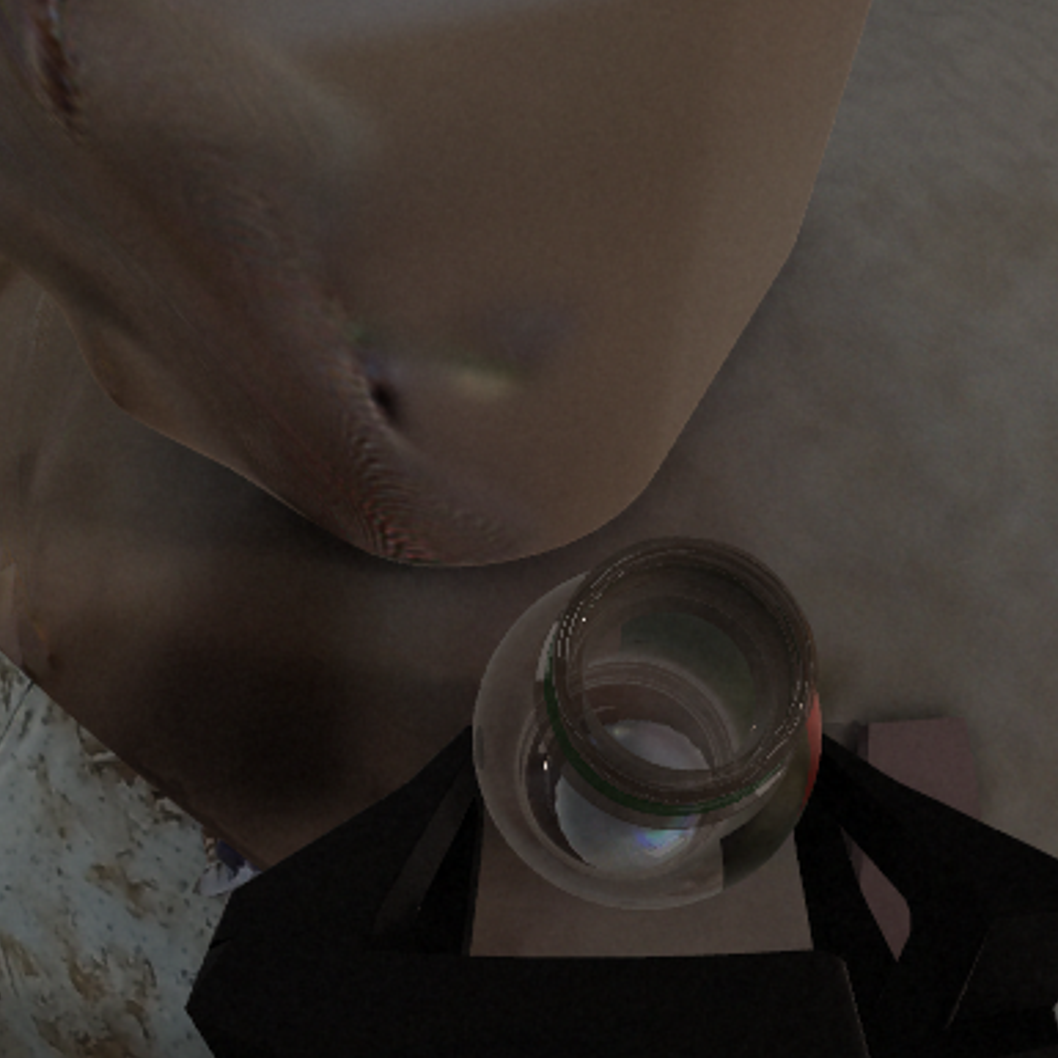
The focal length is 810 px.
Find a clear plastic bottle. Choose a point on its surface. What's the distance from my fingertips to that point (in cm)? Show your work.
Where the fingertips would meet: pixel (639, 750), depth ~ 16.0 cm
Clear plastic bottle: pixel (691, 746), depth ~ 26.3 cm
Ahead = object depth - fingertip depth = 26.3 - 16.0 = 10.3 cm
Right of the fingertips ~ 2.5 cm
Down from the fingertips ~ 1.2 cm
Straight-line distance = sqrt(ahead**2 + right**2 + down**2) = sqrt(10.3**2 + 2.5**2 + 1.2**2) = 10.7 cm
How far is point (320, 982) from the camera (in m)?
0.076
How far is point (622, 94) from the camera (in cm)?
11.1
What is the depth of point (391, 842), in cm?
10.1
